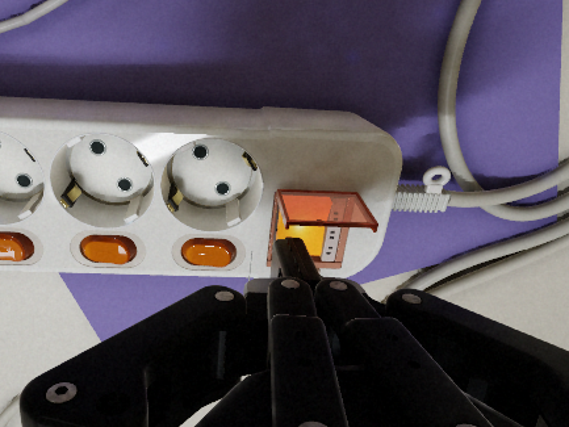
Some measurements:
The tangled white cables at <489, 200> have a depth from the camera of 228 mm.
As far as I can tell, the white power strip at <206, 188> is 195 mm from the camera.
The camera is separated from pixel <176, 377> by 102 mm.
distance from the white power strip at <206, 188> to pixel <170, 70> is roughly 53 mm
The camera sees pixel <559, 298> at a depth of 287 mm.
The tangled white cables at <489, 200> and pixel <559, 298> are 103 mm apart.
Pixel <543, 187> lies at roughly 238 mm from the camera.
The depth of pixel <146, 178> is 189 mm.
